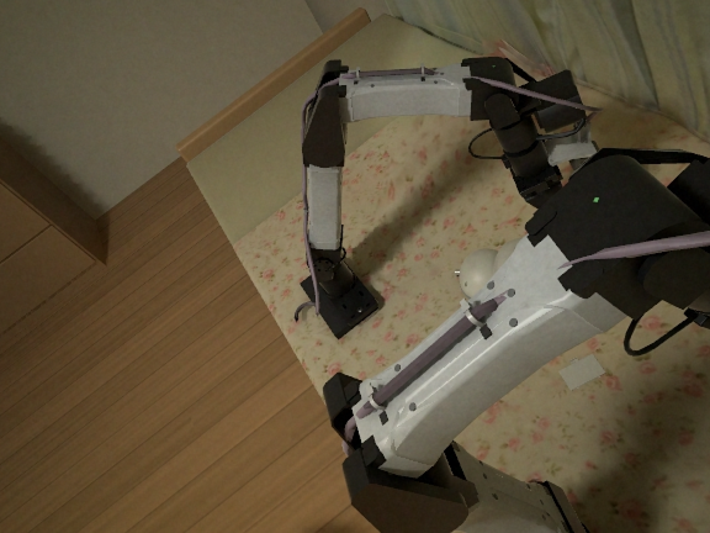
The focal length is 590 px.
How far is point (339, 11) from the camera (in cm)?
250.5
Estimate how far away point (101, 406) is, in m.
2.07
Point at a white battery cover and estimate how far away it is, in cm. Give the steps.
Position in the image: (576, 373)
Edges: (563, 379), (598, 361)
Apparent size = sqrt((598 - 563)^2 + (379 - 361)^2) = 39 px
Actual size ≈ 5.6 cm
Distance from the camera = focal length * actual size / apparent size = 590 * 5.6 / 39 = 84.7 cm
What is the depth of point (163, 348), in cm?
211.7
